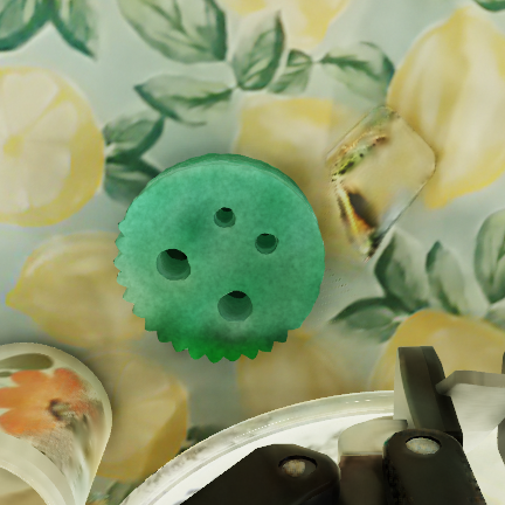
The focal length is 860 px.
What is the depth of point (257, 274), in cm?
38.3
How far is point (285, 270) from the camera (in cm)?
38.2
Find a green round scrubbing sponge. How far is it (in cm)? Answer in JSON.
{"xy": [289, 268], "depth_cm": 38.2}
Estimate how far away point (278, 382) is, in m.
0.445
